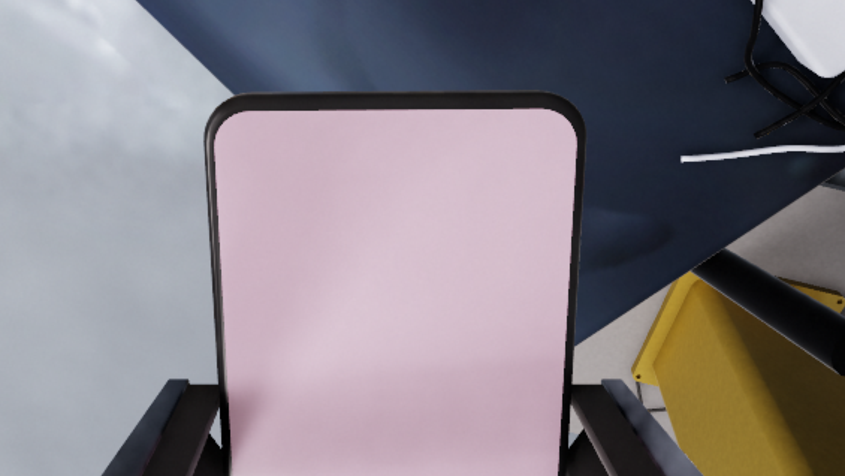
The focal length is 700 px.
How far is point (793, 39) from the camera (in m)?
0.332
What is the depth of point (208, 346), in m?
1.067
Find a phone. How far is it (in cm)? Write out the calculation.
Location: (367, 391)
Edge pixels: (220, 421), (569, 419)
Size in pixels = √((569 − 220)² + (421 − 419)²) = 349 px
True size ≈ 7.3 cm
Depth = focal length × true size ÷ size in pixels = 700 × 7.3 ÷ 349 = 14.6 cm
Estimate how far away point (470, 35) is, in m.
0.379
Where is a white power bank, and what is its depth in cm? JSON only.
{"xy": [818, 0], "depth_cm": 32.2}
